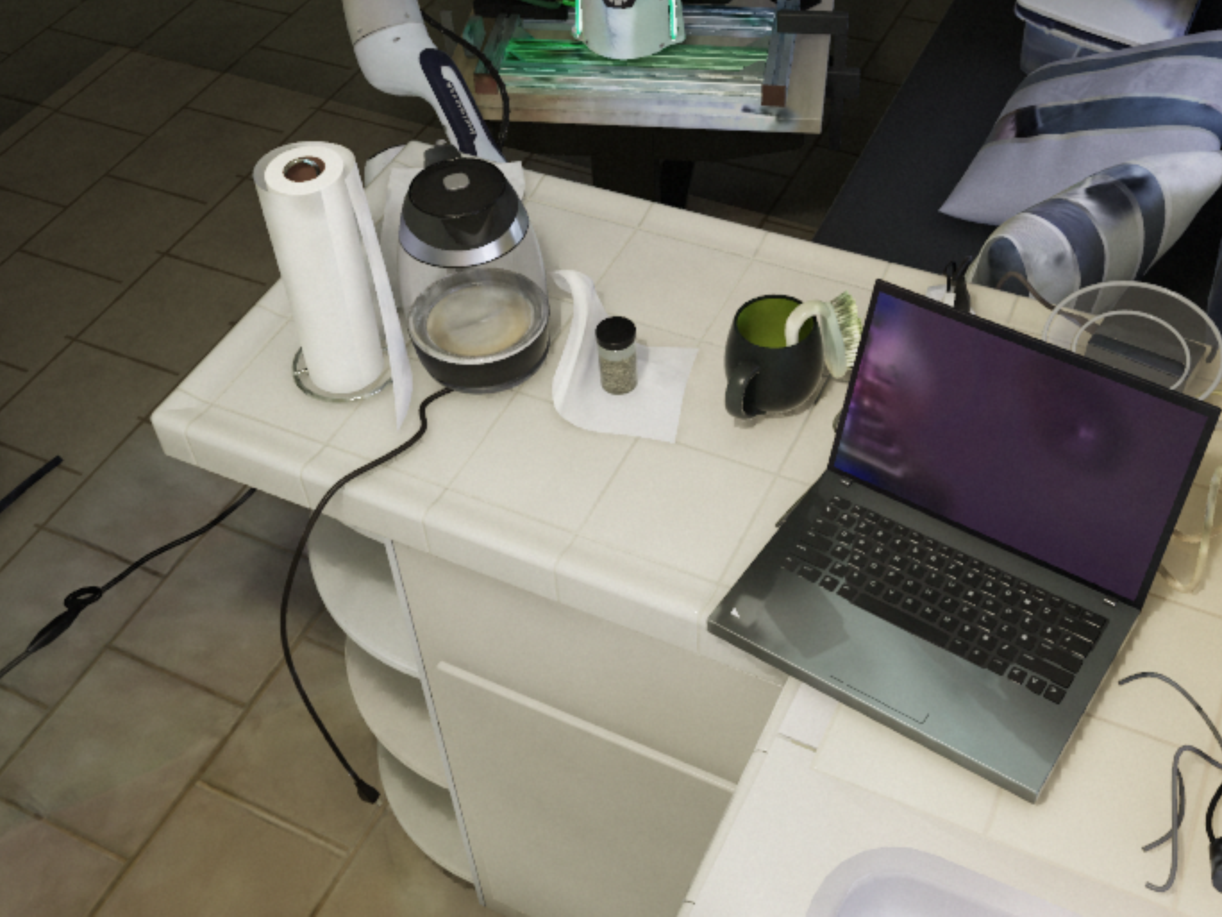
Q: Edge to edge, how wide is the laptop? (Unit: meters)
A: 0.33
Q: How much length does the clear electric kettle located at 468,286 have? (Unit: meters)
A: 0.25
Q: Width of the clear electric kettle located at 468,286 please. (Unit: meters)
A: 0.15
